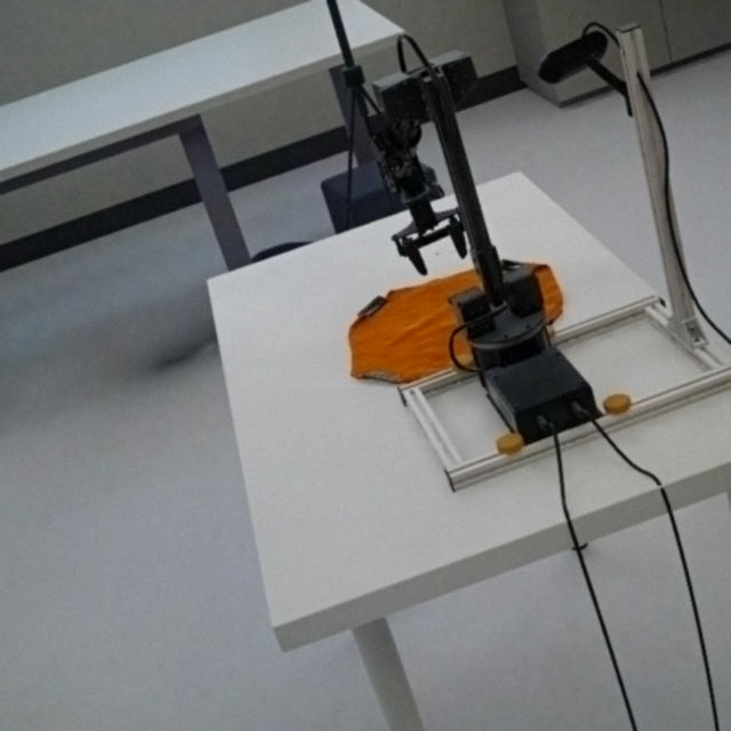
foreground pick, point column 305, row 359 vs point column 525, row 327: point column 525, row 327
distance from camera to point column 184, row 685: 240 cm
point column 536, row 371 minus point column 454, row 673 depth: -80 cm
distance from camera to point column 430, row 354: 166 cm
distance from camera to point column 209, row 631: 253 cm
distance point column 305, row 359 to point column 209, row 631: 96 cm
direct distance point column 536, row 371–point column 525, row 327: 6 cm
